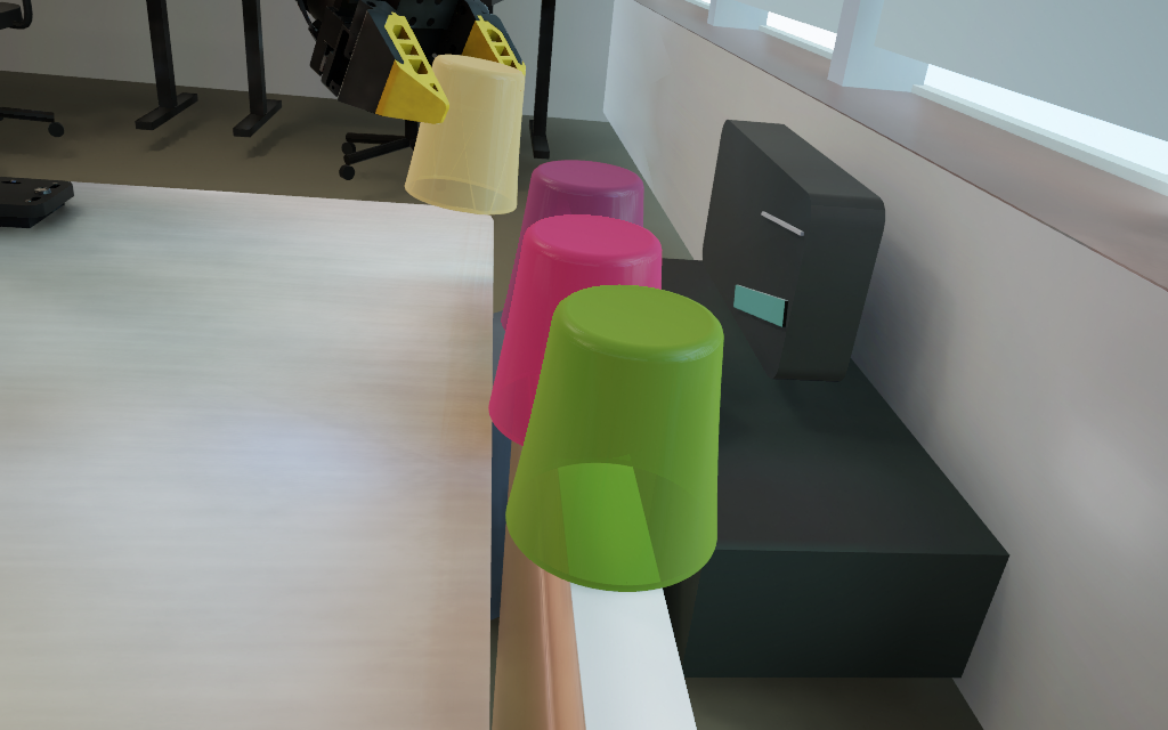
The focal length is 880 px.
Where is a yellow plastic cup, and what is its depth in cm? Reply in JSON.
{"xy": [479, 135], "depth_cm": 52.8}
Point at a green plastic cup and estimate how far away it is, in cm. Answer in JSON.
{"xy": [626, 364], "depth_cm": 26.6}
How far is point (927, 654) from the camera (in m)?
1.34
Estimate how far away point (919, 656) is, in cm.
134.1
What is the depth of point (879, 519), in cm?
131.0
